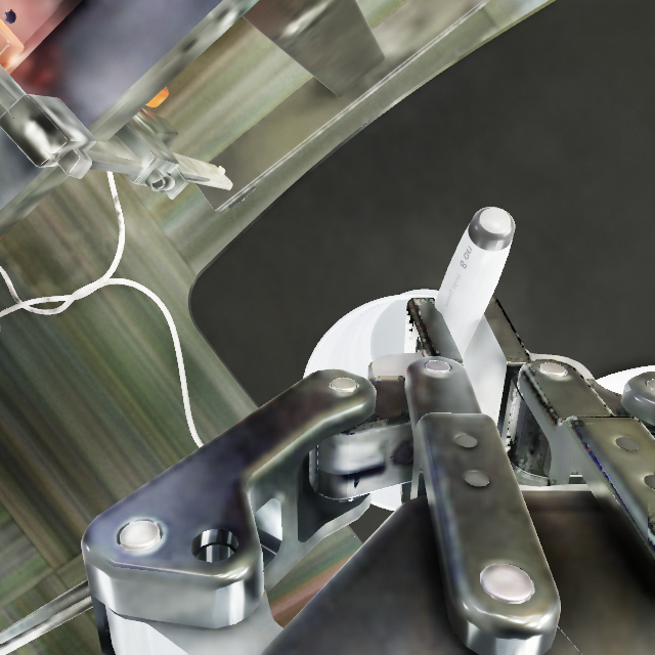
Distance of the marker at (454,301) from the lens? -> About 5.9 in
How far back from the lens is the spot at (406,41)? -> About 35.6 in
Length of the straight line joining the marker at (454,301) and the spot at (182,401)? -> About 42.8 in
